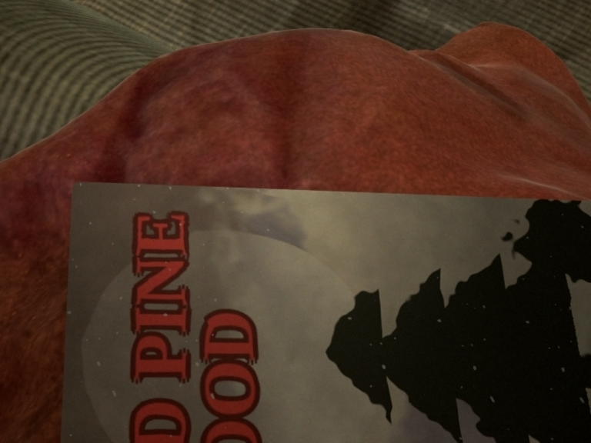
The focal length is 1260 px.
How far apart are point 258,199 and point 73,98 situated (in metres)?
0.143

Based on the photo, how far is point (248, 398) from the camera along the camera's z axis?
29.1cm

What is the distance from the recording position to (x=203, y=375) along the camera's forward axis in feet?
0.960

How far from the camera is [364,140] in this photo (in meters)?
0.380

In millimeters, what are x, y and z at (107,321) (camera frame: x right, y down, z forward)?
(-44, 23, 296)

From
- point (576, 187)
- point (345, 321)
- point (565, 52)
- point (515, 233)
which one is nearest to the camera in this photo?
point (345, 321)

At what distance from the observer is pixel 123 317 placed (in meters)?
0.297

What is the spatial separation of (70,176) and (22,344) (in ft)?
0.176

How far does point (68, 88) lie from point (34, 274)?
0.320 feet

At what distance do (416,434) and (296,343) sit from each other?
0.035m

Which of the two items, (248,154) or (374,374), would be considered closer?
(374,374)

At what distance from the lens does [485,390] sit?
0.989ft

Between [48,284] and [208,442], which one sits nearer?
[208,442]

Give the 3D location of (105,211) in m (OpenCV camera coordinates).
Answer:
(-0.047, -0.003, 0.311)

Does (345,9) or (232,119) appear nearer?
(232,119)

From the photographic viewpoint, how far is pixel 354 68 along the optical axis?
0.405m

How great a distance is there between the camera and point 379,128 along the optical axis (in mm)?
386

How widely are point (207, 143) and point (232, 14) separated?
44.7cm

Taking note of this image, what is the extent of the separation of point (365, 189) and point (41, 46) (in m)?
0.154

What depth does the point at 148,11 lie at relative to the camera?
0.808 metres

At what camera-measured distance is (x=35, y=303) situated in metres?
0.356

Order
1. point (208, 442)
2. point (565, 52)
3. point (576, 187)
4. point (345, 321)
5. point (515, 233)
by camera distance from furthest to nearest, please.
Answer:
1. point (565, 52)
2. point (576, 187)
3. point (515, 233)
4. point (345, 321)
5. point (208, 442)

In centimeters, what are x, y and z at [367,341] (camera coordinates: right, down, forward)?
(1.7, 2.9, 30.4)
